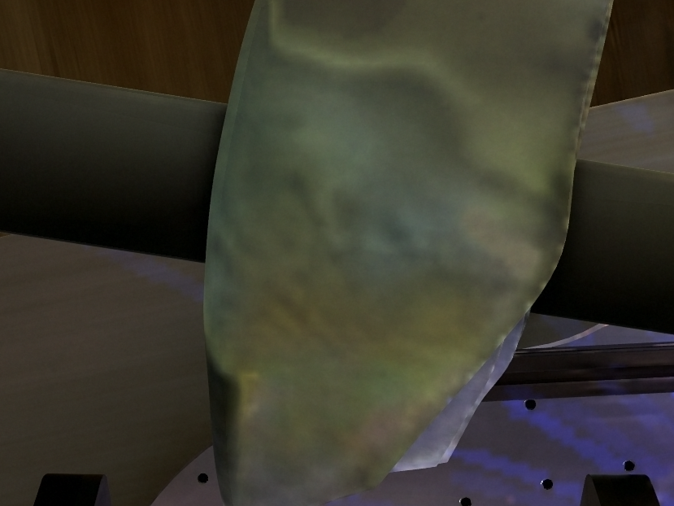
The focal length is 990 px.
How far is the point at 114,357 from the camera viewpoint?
470 mm

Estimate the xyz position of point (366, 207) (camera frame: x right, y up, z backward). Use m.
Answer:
(0.003, 0.005, -0.108)

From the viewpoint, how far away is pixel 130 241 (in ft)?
0.401

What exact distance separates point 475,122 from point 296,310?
2.9 centimetres

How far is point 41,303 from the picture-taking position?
0.467 m

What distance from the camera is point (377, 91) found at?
11.0 centimetres

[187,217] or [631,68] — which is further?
[631,68]

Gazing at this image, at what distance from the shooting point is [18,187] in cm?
12.1

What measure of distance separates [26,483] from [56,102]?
1.292ft

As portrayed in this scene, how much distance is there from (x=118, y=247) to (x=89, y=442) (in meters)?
0.374

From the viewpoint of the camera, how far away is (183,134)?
12.1cm

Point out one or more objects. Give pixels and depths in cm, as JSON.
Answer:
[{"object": "cloth", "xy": [365, 134], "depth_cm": 10.9}]

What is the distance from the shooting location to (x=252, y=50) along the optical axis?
0.114 m

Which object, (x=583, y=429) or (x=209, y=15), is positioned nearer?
(x=583, y=429)

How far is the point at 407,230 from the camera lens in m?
0.107

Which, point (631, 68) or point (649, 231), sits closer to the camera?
point (649, 231)

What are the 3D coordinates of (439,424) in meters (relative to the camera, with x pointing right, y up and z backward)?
(0.013, -0.022, -0.128)

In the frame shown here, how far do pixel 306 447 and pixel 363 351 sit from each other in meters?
0.018
